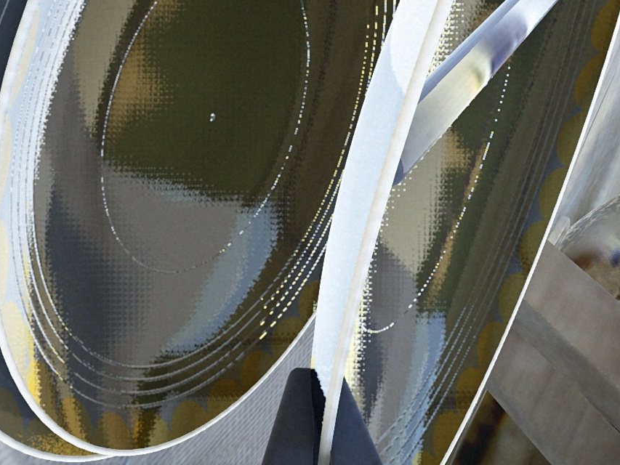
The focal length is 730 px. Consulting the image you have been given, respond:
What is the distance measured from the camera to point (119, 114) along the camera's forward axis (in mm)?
190

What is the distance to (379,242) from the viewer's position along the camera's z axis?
6.81 inches

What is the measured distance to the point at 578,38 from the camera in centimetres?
24.6

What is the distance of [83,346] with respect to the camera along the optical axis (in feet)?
0.65

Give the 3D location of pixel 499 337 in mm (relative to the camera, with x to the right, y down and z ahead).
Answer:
(68, 38, 265)

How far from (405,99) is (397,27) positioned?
0.064ft

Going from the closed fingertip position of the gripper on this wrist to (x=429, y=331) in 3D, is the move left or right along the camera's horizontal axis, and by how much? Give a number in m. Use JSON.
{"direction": "right", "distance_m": 0.037}

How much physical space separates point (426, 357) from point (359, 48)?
124mm

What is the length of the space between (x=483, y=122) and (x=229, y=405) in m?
0.13

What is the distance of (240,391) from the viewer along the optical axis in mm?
270

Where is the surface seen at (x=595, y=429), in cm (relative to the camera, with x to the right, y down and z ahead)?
(19.7, 13.6, 50.9)

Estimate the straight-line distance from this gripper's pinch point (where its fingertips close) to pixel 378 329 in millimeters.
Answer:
64

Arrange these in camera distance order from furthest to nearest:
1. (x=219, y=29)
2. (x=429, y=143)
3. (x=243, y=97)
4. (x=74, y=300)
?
(x=243, y=97), (x=219, y=29), (x=74, y=300), (x=429, y=143)

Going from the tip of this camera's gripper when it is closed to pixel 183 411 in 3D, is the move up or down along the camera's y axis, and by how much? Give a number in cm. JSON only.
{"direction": "down", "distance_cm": 3.3}

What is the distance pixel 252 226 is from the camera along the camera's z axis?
273 millimetres

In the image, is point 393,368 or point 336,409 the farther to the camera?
point 393,368

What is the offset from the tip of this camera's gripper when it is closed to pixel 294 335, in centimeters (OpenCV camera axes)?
(-0.7, 1.4, 16.6)

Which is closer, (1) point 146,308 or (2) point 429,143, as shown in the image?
(2) point 429,143

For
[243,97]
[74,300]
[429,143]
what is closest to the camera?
[429,143]

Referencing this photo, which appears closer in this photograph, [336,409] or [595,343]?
[336,409]

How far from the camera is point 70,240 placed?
7.28 inches

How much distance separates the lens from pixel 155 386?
233 millimetres

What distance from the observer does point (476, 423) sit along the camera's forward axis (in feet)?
4.39

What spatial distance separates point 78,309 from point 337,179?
0.458 ft

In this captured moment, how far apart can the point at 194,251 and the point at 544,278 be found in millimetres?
268

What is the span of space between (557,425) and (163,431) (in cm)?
36.8

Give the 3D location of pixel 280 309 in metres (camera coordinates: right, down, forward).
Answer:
(-0.012, 0.031, 0.292)
